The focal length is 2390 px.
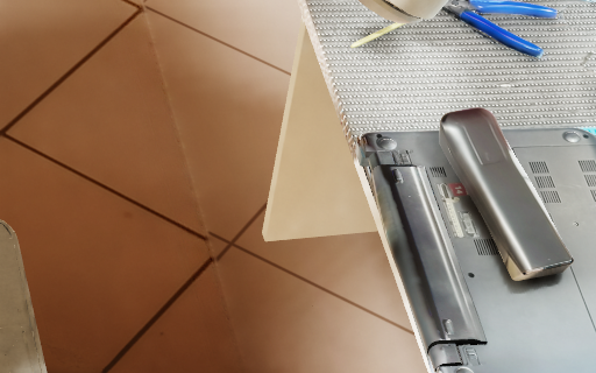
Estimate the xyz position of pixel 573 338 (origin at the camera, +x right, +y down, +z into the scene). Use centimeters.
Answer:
(23.9, 13.2, 207.8)

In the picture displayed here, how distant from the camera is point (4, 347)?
8.687 ft

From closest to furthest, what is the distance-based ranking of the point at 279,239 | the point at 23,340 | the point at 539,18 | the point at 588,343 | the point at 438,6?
the point at 438,6
the point at 588,343
the point at 539,18
the point at 23,340
the point at 279,239

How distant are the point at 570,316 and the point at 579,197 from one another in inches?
6.27

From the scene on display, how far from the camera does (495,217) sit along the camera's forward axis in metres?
2.153

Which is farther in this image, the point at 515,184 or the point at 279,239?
the point at 279,239

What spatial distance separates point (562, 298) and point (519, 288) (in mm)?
39

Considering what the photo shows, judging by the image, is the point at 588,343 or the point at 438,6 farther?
the point at 588,343

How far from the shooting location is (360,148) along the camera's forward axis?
7.328 feet

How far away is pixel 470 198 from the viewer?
2.194 meters

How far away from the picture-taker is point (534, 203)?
2168 millimetres

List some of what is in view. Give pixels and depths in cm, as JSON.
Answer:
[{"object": "long dark rounded bar", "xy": [488, 160], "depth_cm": 219.6}, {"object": "laptop battery", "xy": [398, 184], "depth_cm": 218.9}, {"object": "blue pliers", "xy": [525, 47], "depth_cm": 240.6}, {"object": "yellow stick", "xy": [356, 43], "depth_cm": 238.2}]

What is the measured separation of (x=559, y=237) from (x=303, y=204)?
105.6 cm

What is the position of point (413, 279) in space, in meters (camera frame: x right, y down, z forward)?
(0.102, 0.081, 2.097)

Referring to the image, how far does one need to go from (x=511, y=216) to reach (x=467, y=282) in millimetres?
84

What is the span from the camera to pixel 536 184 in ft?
7.288

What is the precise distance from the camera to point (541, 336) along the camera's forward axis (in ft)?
6.804

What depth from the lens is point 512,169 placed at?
219.3 centimetres
